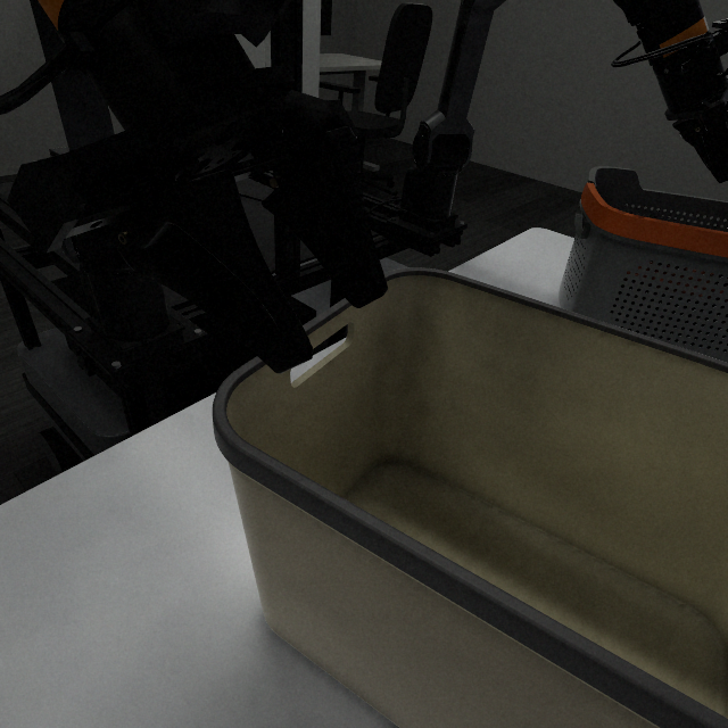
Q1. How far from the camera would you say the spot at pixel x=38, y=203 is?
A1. Its depth is about 14.7 centimeters.

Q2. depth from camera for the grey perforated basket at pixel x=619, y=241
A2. Roughly 65.9 centimeters from the viewpoint.

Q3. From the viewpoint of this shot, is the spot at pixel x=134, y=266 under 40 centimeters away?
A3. Yes.

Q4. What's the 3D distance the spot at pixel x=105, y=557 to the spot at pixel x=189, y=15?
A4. It's about 40.1 centimeters.

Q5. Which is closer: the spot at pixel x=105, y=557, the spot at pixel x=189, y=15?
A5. That would be the spot at pixel x=189, y=15.

